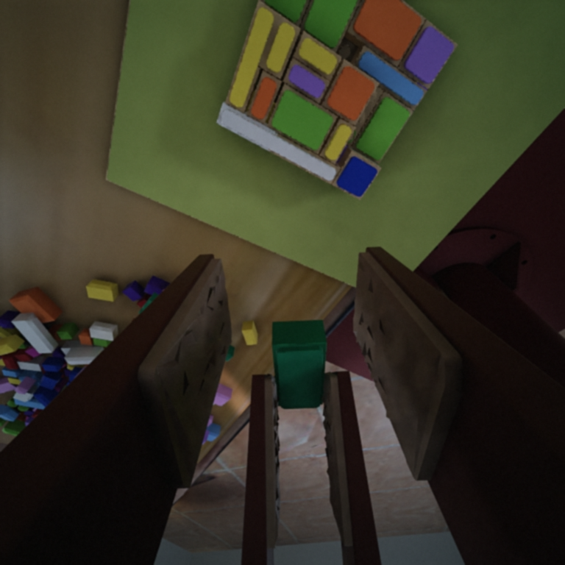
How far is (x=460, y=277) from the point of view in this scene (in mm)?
441

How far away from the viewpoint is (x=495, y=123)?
0.14 metres

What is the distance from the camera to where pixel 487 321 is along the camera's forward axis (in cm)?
37.0

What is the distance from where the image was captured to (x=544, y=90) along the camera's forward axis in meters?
0.13

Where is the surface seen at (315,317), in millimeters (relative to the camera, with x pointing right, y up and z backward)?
(25, -27, -216)

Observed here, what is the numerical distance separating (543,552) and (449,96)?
163mm

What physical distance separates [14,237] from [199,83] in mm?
151

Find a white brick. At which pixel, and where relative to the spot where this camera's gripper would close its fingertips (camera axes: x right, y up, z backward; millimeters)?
(32, 330), offset (-175, -30, -122)

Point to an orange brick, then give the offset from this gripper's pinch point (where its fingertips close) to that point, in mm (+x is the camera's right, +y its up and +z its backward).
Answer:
[26, 305], offset (-176, -12, -119)

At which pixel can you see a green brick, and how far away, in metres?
(304, 385), 0.089 metres

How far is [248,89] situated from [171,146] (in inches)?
2.24

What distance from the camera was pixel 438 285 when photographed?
18.04 inches

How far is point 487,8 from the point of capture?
11.3 cm

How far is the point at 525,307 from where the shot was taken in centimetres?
37.6

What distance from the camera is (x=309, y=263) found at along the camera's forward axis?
183 millimetres

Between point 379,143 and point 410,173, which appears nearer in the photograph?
point 379,143

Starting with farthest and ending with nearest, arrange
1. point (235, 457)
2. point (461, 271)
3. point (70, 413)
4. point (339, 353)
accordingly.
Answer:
point (235, 457) → point (339, 353) → point (461, 271) → point (70, 413)

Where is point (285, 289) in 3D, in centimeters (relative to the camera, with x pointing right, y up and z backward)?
(0.2, -0.5, -20.0)

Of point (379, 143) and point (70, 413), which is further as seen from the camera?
point (379, 143)
